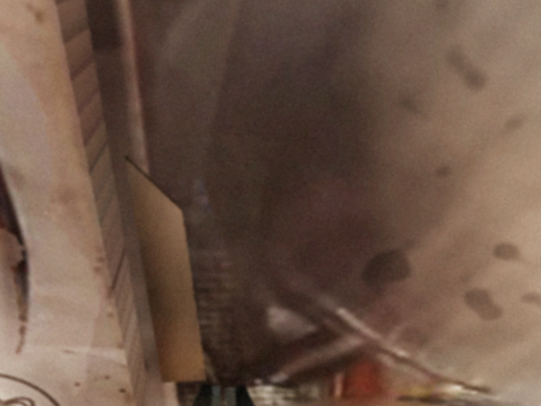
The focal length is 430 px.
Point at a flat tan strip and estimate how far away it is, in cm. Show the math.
Location: (170, 270)
Edge pixels: (144, 271), (189, 264)
Size in pixels = sqrt((189 - 144)^2 + (271 - 264)^2) = 46 px
Physical size: about 1.0 cm
Distance = focal length * physical size / size in pixels = 430 * 1.0 / 46 = 9.3 cm
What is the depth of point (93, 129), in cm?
7.0
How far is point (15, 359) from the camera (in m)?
0.093
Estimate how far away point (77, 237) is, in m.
0.075
